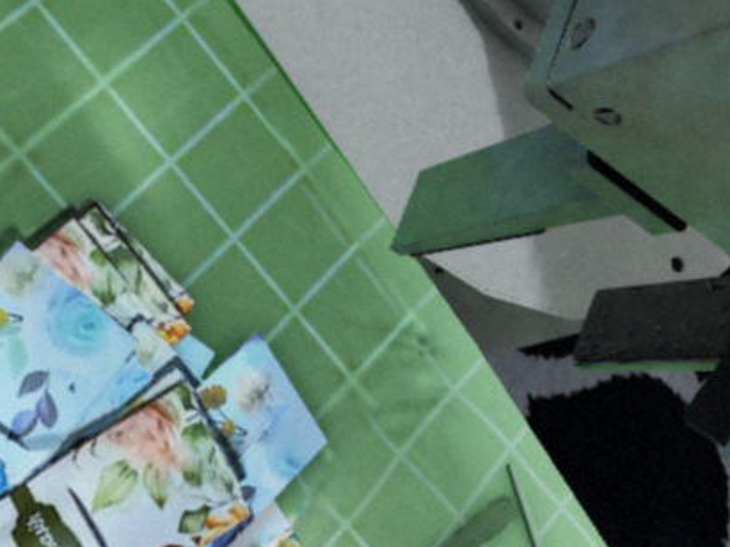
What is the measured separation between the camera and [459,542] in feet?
1.689

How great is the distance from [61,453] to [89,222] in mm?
93

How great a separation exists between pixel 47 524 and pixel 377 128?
33.9cm

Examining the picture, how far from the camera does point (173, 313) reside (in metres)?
0.457

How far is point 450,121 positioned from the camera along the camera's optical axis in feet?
2.274

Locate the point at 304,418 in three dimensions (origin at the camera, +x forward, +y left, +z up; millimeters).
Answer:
(477, 26, -61)

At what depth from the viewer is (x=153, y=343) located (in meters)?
0.445

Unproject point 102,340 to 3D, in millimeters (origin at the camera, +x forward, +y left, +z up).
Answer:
(427, 100, -25)

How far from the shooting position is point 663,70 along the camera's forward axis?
16.9cm

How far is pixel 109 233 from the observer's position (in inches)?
17.68

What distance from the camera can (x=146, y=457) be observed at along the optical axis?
424mm

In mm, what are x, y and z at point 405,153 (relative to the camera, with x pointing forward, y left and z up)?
(669, -22, 67)

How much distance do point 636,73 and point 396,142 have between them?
498mm

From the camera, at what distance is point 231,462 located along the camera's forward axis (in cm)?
45.2

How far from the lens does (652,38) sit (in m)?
0.168
